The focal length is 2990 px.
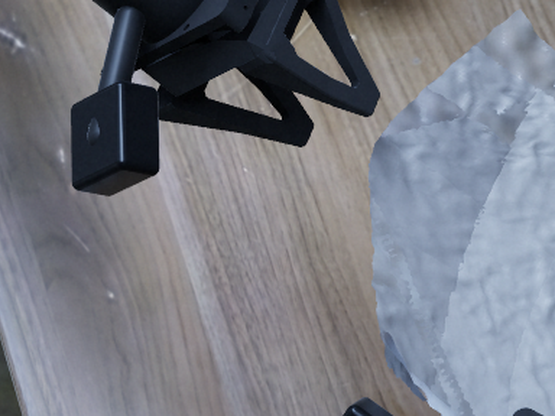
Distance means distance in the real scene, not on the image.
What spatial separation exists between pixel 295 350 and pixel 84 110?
327 millimetres

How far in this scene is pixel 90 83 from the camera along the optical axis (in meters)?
1.709

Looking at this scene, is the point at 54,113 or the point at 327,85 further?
the point at 54,113

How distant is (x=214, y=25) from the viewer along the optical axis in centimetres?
134.0

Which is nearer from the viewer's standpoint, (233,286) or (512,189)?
(512,189)

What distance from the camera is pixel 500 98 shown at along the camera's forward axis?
1482 millimetres

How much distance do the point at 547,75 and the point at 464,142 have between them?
0.064 m

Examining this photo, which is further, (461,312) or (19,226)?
(19,226)

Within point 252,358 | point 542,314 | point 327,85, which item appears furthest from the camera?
point 252,358

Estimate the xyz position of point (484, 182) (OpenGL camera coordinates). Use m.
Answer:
(0.102, 0.012, -1.469)

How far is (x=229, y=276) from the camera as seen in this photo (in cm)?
165.2

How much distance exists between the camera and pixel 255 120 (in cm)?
142.6

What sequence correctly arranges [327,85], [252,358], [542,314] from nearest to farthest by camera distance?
[327,85], [542,314], [252,358]

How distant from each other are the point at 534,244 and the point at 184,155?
0.279m

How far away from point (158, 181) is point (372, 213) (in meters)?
0.287

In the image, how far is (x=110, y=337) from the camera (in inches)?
64.45

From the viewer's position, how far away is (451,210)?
57.23 inches

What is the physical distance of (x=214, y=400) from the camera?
1.619 meters

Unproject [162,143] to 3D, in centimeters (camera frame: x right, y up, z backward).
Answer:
(-6.5, 3.6, -169.0)

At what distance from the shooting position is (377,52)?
67.46 inches

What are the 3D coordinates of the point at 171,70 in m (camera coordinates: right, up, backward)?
(-0.049, 0.064, -1.380)

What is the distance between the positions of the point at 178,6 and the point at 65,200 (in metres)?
0.337

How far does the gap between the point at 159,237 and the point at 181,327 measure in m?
0.056
